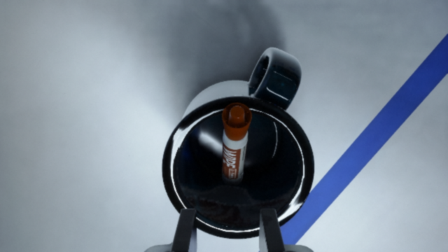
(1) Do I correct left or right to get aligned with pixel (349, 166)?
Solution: right
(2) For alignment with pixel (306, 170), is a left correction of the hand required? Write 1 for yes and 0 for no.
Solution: 0
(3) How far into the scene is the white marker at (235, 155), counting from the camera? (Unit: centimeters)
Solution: 30.3
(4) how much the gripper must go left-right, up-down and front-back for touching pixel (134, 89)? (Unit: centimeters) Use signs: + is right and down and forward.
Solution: [-8.0, -2.6, +18.2]
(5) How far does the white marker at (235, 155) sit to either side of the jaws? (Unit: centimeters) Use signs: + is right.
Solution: +0.6
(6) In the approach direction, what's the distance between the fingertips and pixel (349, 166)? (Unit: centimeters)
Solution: 18.0
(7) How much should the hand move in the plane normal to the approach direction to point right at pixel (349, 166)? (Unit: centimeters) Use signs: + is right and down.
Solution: [+11.2, +4.4]
